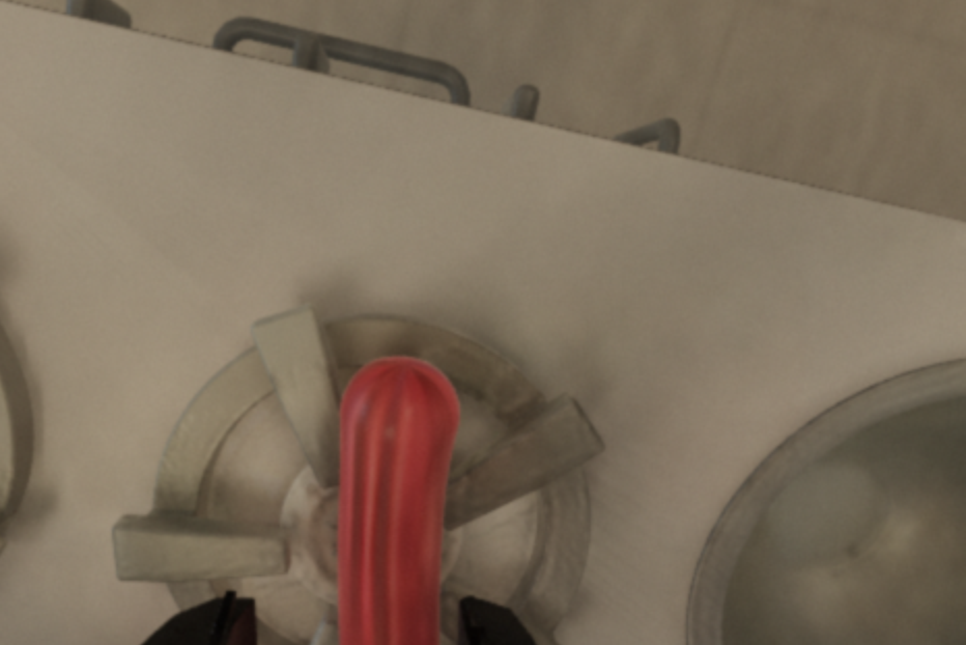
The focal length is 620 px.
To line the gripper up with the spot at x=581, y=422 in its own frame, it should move 5.6 cm right and 4.2 cm up.
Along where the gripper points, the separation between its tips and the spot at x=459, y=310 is 5.1 cm.
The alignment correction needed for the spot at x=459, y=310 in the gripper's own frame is 2.7 cm right and 6.7 cm up.
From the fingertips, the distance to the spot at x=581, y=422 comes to 7.6 cm.
